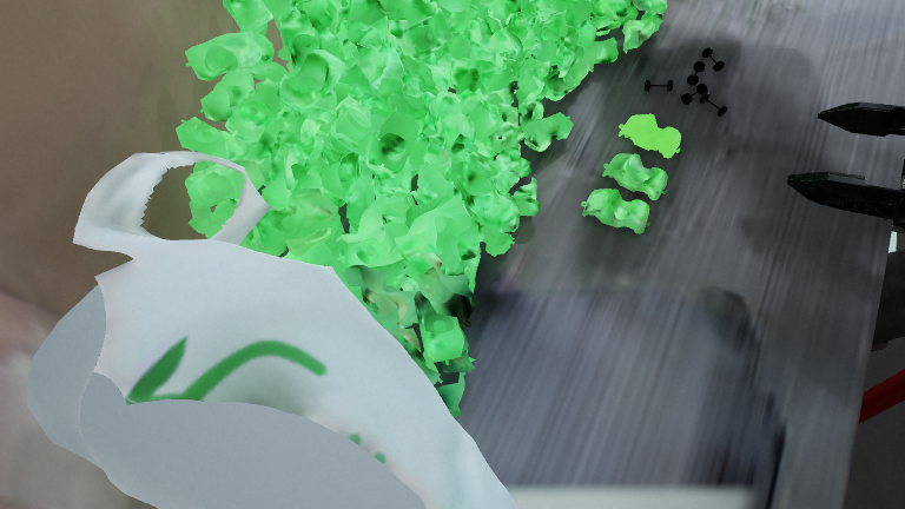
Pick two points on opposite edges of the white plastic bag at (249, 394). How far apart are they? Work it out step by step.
Real span ≈ 12.9 cm
Opposite edges: (134, 497), (358, 299)
Apparent span = sqrt((358 - 134)^2 + (497 - 299)^2) = 299 px
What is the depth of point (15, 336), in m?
0.361
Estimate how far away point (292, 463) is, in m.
0.231
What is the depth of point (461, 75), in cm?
55.1
